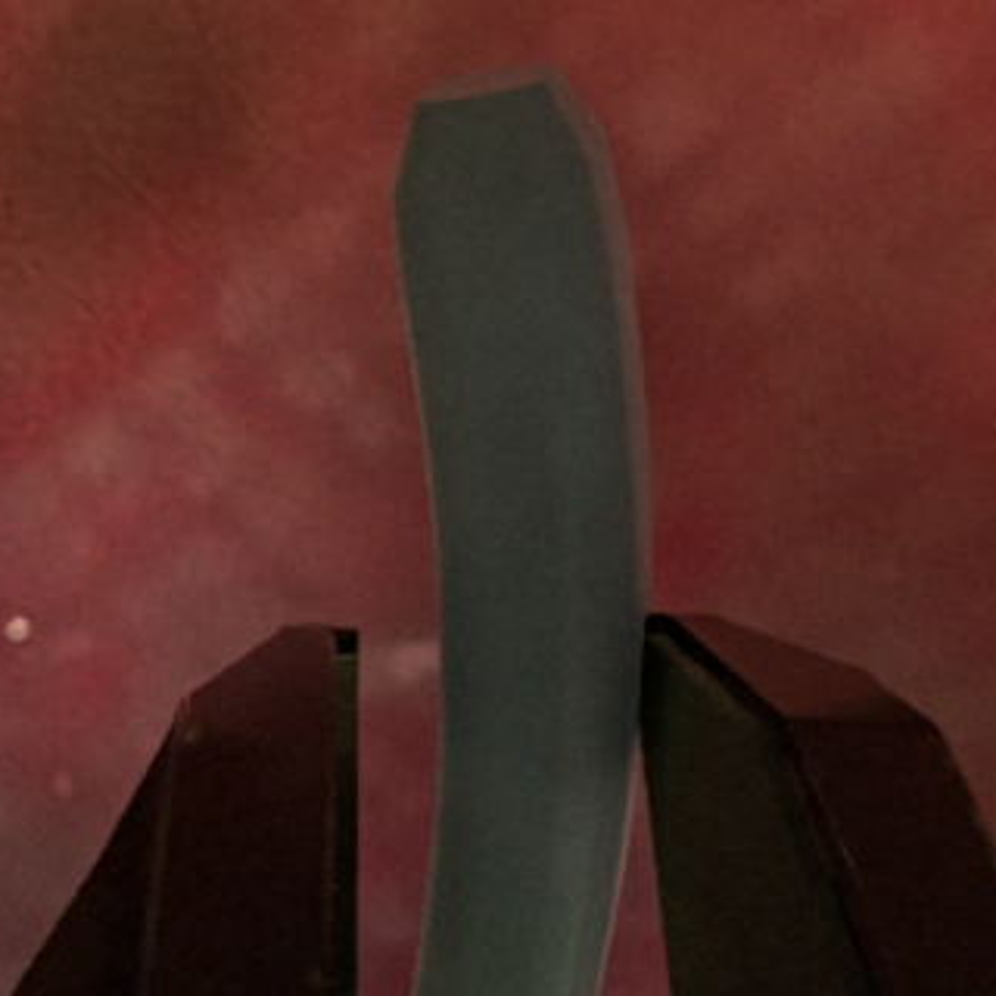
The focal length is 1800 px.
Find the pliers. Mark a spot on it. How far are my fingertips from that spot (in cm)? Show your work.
Where the fingertips would meet: at (513, 650), depth: about 11.2 cm
Pliers: at (540, 356), depth: about 9.6 cm
Forward = object depth - fingertip depth = 9.6 - 11.2 = -1.6 cm
Right of the fingertips: about 0.0 cm
Down from the fingertips: about -1.7 cm
Total distance = sqrt(forward^2 + right^2 + down^2) = sqrt((-1.6)^2 + 0.0^2 + (-1.7)^2) = 2.3 cm
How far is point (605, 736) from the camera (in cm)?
10.5
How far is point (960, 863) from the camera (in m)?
0.07
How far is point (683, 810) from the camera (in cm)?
9.6
